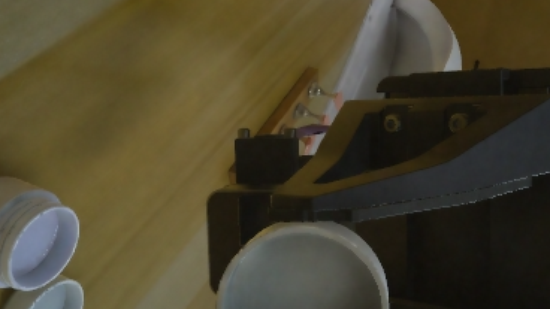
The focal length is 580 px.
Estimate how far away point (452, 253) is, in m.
0.185
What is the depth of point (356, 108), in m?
0.180
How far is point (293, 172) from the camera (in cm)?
21.4
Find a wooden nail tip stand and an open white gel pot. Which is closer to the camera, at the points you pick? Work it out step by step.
Wooden nail tip stand: at (305, 81), depth ~ 41.3 cm
Open white gel pot: at (21, 215), depth ~ 17.7 cm
Comparison: 17.7 < 41.3
Closer to the camera: open white gel pot
